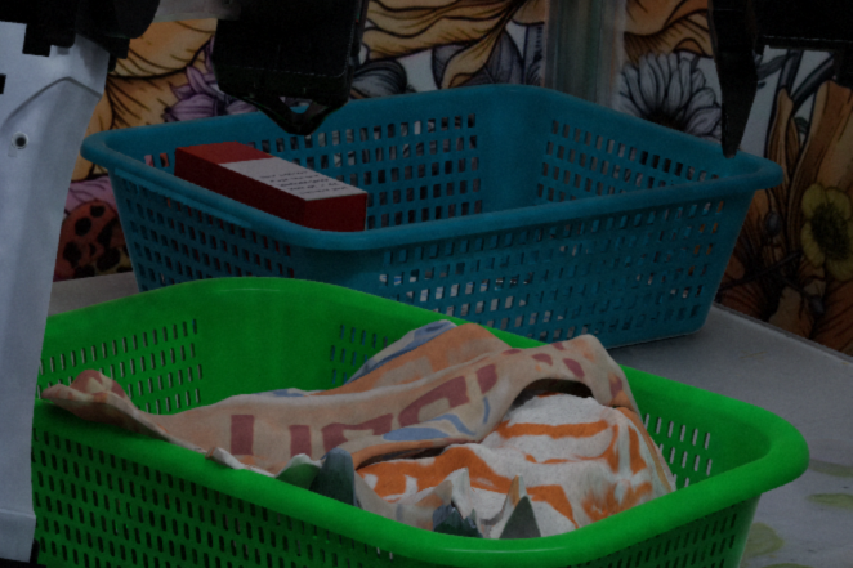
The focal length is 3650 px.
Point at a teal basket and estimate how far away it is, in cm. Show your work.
Pixel: (507, 108)
Opposite edges: (82, 156), (736, 239)
Size in the image = sqrt((736 - 82)**2 + (239 - 156)**2) = 659 px
Real size ~ 38.4 cm
Depth = focal length * real size / size in the image = 3650 * 38.4 / 659 = 212.7 cm
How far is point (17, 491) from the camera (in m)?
1.34
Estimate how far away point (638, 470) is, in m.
1.66
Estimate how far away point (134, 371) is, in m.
1.83
